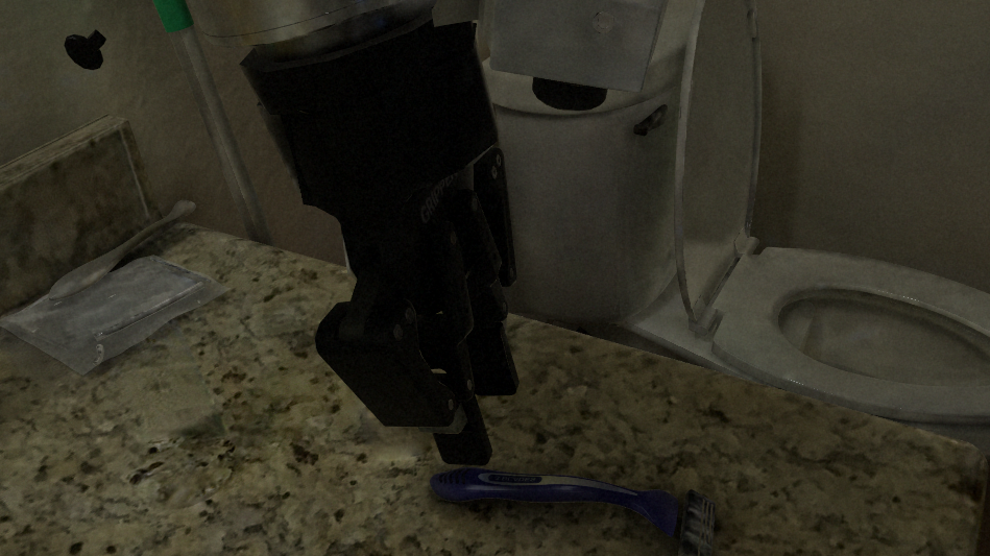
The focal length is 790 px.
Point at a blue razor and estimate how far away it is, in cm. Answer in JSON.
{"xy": [491, 487], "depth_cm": 36.1}
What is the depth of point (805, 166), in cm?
143.9
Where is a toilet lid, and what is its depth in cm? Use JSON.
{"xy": [708, 156], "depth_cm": 103.8}
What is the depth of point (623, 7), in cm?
17.0
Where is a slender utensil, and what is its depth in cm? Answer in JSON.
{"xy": [69, 286], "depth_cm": 51.2}
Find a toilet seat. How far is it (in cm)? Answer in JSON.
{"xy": [768, 284], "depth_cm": 117.3}
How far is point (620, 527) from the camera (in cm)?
35.5
